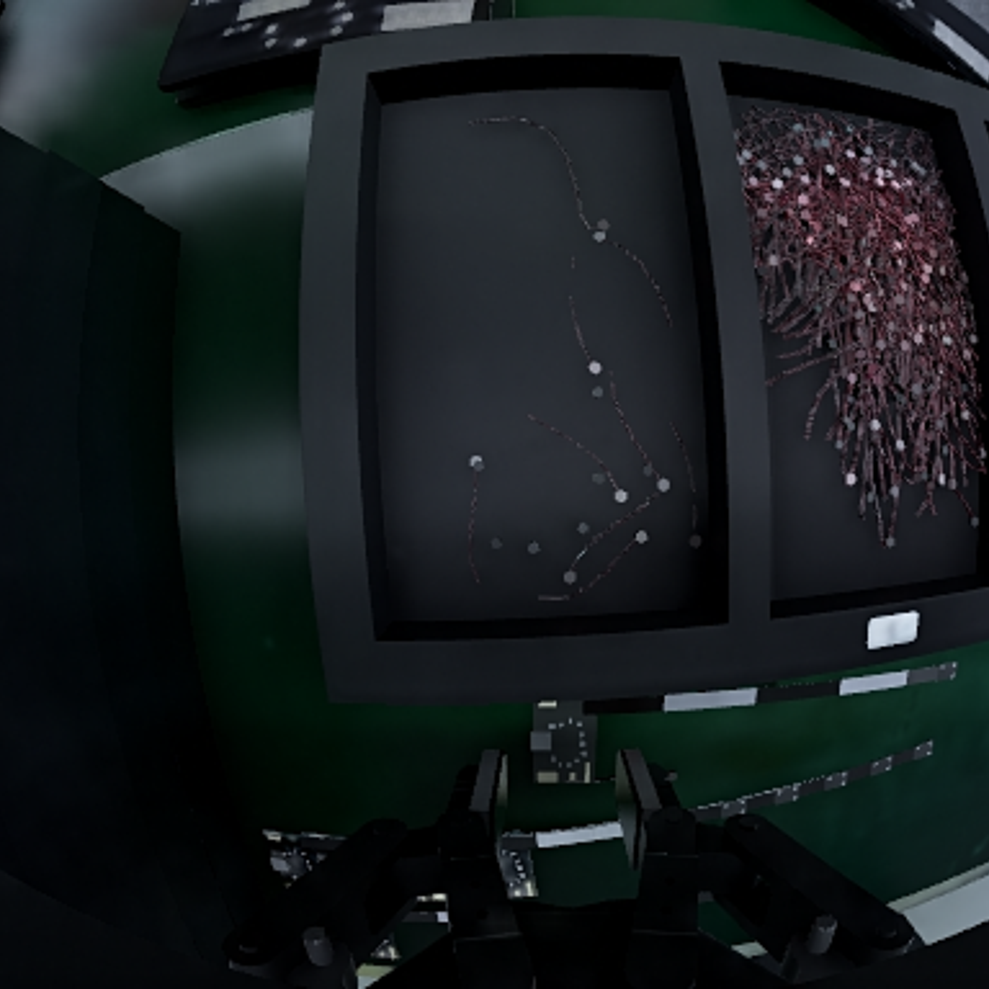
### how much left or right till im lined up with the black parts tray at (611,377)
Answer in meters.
right by 0.015

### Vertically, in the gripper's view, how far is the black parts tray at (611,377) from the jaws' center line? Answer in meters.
up by 0.126

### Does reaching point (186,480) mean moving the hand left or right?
left

